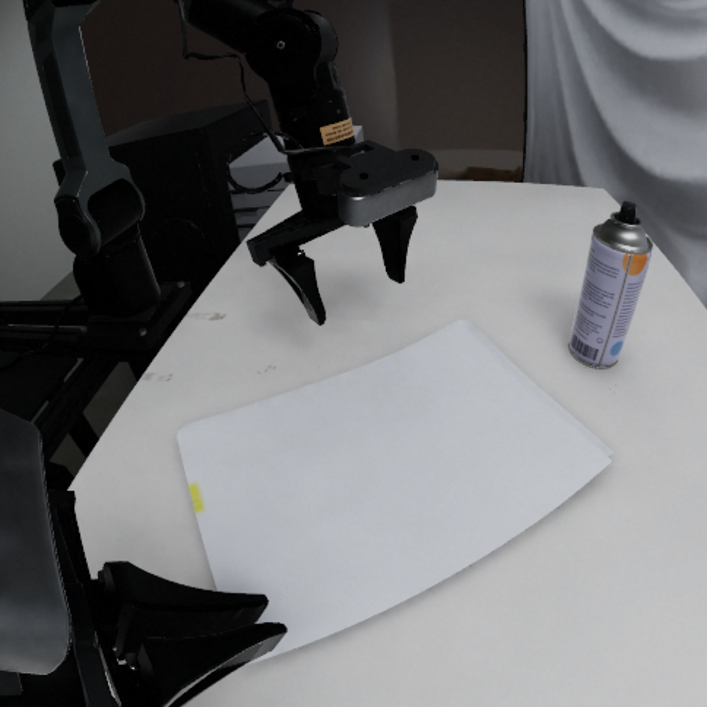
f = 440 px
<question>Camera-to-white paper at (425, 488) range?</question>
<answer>31 cm</answer>
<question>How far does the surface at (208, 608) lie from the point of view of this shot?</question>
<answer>15 cm</answer>
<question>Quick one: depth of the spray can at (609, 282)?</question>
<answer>34 cm</answer>
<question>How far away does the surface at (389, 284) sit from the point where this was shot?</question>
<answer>55 cm</answer>
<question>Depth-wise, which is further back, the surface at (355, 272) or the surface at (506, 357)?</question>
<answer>the surface at (355, 272)</answer>
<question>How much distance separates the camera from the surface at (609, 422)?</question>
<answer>35 cm</answer>
